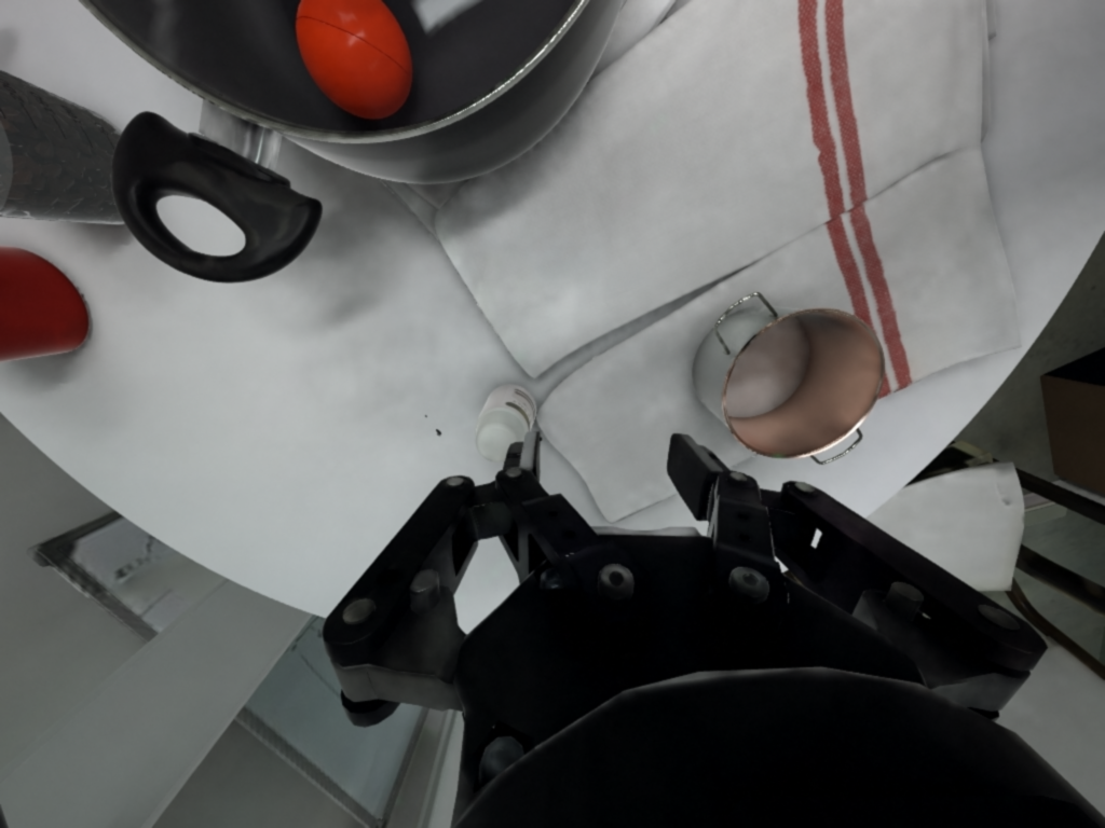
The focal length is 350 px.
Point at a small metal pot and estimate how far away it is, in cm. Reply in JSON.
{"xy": [829, 388], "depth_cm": 24.6}
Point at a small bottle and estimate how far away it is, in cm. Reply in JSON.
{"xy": [513, 402], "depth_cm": 25.3}
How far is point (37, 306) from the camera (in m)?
0.248
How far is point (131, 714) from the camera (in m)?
0.441
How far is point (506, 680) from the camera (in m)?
0.058
